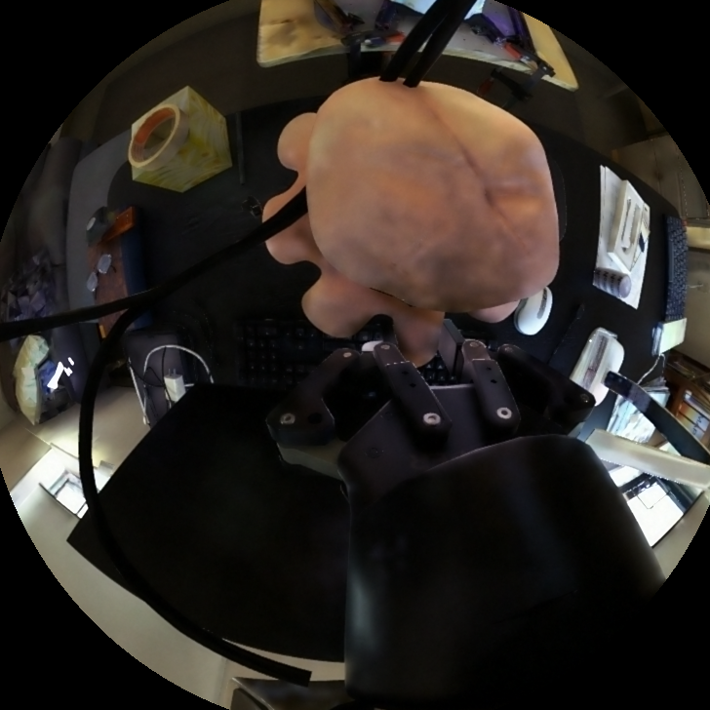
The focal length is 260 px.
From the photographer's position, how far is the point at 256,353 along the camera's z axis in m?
0.402

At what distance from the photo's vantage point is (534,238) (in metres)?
0.060

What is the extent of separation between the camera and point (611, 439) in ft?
0.632

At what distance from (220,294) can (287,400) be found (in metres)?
0.387

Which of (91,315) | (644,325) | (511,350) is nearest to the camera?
(91,315)

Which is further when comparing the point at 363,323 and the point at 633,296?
the point at 633,296

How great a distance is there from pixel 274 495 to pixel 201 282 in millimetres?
373

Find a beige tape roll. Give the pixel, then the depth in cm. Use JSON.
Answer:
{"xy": [178, 133], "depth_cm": 18.0}

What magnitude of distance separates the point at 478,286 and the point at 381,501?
6.9 centimetres

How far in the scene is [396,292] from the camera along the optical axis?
9.8 cm

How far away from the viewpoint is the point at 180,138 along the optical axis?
190 mm

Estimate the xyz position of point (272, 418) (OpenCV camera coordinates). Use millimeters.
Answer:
(-28, 22, 84)

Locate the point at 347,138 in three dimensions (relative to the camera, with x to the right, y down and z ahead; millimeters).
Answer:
(-3, -67, 62)

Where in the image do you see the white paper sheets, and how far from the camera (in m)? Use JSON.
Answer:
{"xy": [610, 214], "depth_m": 0.301}

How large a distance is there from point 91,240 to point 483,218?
0.558 metres

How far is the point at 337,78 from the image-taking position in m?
0.733

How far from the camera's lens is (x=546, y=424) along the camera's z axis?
0.074 meters

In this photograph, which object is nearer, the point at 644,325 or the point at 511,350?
the point at 511,350

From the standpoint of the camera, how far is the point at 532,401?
0.107 m
